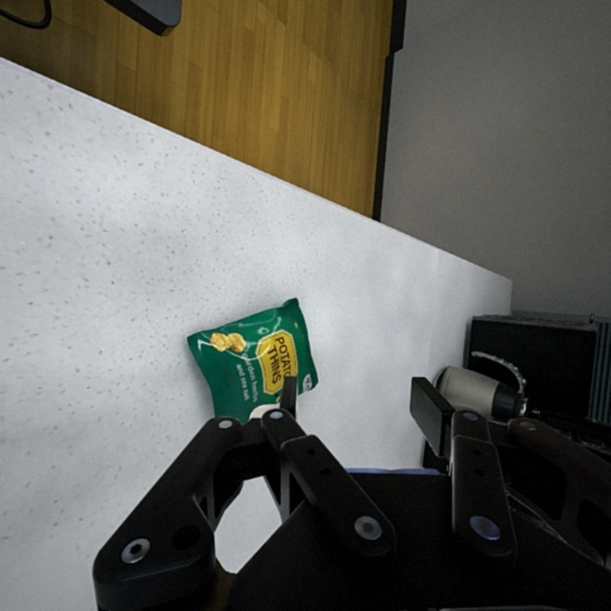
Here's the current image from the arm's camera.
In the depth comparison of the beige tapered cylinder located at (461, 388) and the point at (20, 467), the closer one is the point at (20, 467).
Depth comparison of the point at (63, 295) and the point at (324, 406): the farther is the point at (324, 406).
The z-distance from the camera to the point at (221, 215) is 33.2 centimeters.
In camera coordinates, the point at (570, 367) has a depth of 82.9 centimeters.
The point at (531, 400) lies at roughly 88.5 centimeters from the camera.
